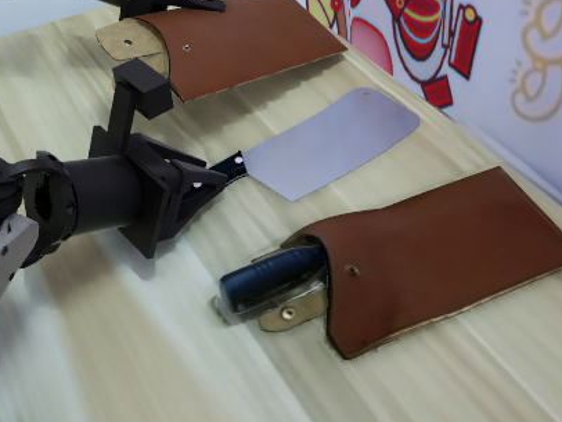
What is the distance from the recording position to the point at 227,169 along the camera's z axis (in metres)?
0.590

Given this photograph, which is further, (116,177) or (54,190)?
(116,177)

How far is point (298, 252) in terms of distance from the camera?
19.57 inches

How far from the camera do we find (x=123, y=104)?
0.463 meters

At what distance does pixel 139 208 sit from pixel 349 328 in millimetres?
185

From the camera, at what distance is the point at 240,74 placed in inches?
24.40

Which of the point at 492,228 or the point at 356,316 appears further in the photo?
the point at 492,228

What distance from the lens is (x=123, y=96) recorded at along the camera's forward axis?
461mm

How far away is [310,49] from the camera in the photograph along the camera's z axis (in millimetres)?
687

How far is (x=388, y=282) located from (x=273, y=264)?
0.089 m

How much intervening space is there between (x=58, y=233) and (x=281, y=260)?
0.541 feet

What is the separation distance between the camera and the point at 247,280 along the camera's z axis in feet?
1.570

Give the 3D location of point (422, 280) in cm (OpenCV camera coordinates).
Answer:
(11.0, 5.4, 49.7)

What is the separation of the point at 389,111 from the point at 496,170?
127 millimetres

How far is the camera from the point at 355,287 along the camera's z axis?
485 millimetres

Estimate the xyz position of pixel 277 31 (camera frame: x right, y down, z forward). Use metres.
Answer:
(-0.004, -0.192, 0.686)

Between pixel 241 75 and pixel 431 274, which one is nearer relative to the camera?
pixel 431 274
